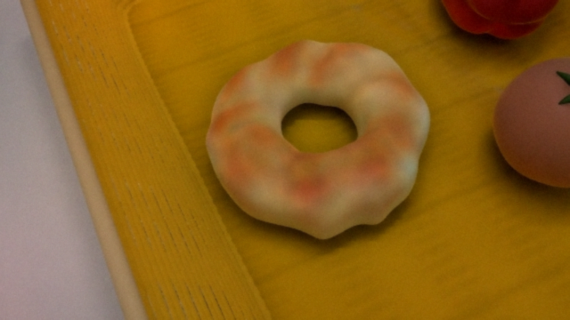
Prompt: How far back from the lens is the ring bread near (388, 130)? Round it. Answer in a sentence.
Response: The camera is 0.21 m from the ring bread near (388, 130).

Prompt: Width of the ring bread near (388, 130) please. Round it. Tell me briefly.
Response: 0.10 m, roughly.

